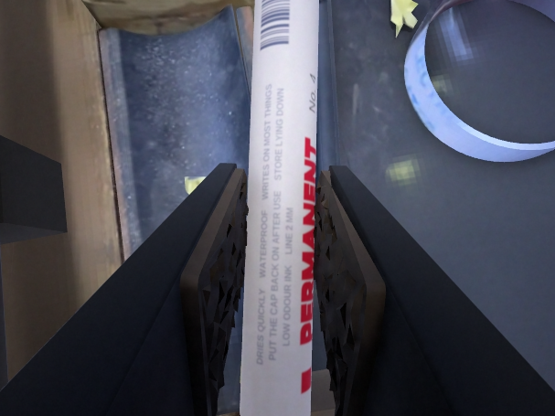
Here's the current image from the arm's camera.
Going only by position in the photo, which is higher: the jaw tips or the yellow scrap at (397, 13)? the yellow scrap at (397, 13)
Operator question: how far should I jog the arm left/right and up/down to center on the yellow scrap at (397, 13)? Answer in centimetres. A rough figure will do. right by 6 and up by 6
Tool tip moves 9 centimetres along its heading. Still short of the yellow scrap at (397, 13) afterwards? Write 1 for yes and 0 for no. 1
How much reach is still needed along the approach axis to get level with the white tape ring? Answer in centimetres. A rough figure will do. 9
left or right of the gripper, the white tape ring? right
